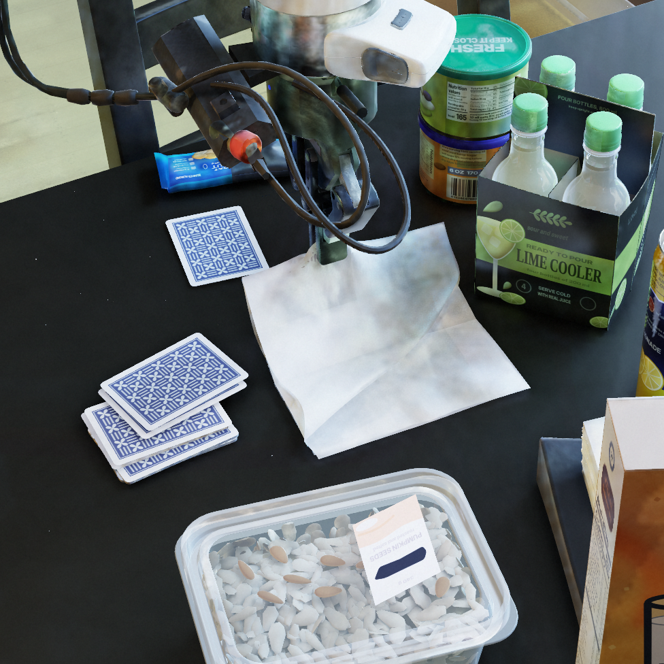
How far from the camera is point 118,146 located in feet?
4.838

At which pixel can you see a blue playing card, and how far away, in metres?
[216,256], 1.370 metres

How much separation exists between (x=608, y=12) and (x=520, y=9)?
18.4 centimetres

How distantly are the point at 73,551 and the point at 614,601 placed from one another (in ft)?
1.381

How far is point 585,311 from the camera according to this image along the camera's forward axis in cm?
129.4

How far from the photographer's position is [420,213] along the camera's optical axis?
1.410m

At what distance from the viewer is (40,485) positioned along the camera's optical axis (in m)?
1.190

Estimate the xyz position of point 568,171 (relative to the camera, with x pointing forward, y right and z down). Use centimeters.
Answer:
(126.5, 17.1, -11.6)

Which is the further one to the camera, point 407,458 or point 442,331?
point 442,331

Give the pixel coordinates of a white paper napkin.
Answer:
[407,307]

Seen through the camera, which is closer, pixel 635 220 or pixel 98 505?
pixel 98 505

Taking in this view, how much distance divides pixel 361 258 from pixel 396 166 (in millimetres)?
210

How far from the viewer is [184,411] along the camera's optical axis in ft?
4.018

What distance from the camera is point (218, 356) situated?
4.156ft

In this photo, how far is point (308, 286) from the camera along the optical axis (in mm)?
1276

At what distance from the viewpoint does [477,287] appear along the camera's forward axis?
4.352 ft

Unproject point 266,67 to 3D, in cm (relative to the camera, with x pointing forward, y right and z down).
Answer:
(107.7, -4.0, -16.3)

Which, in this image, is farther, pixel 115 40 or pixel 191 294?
pixel 115 40

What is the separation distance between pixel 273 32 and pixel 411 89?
44.8cm

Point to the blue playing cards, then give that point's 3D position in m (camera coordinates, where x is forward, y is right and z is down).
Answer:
(143, 384), at (1.246, -0.134, 0.038)
